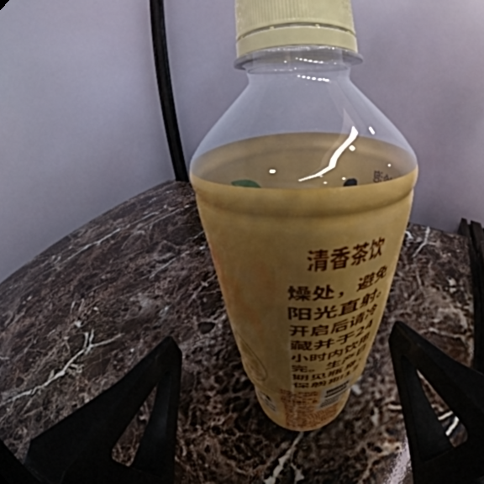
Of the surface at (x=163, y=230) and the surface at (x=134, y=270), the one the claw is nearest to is the surface at (x=134, y=270).
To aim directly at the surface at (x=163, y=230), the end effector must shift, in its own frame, down.
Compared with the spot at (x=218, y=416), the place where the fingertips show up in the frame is higher.
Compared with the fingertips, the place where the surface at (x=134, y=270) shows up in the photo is higher.
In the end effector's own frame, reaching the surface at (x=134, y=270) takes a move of 19.3 centimeters left, 10.2 centimeters down and 18.0 centimeters forward.
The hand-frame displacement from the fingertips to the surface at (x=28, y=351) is 30.6 centimeters left, 11.7 centimeters down and 2.2 centimeters forward.
